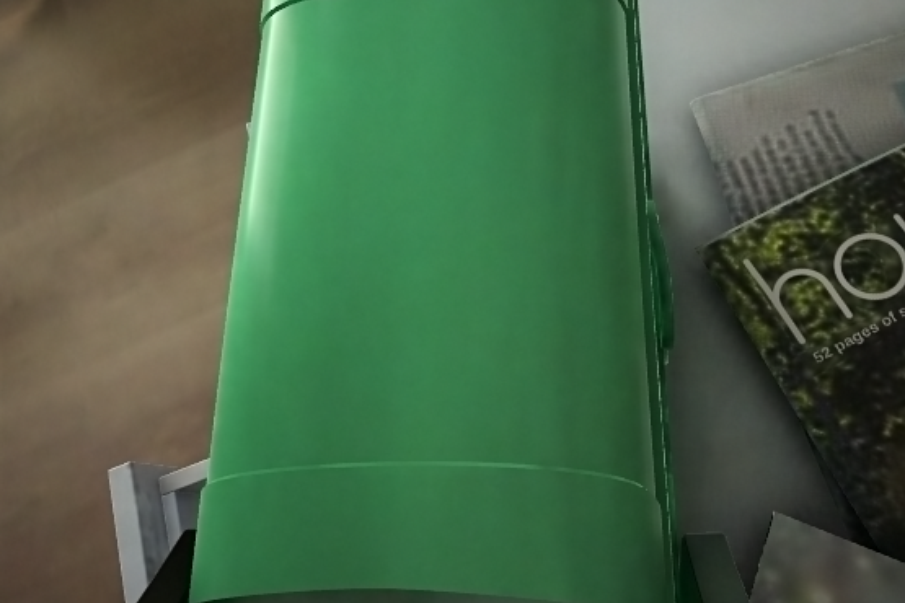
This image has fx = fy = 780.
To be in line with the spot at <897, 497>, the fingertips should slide 10 cm to the right.
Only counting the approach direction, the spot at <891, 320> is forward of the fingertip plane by 5 cm.
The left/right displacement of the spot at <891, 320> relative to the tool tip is 10 cm to the right.
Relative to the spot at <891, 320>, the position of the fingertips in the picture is lower.
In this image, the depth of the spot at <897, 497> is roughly 17 cm.
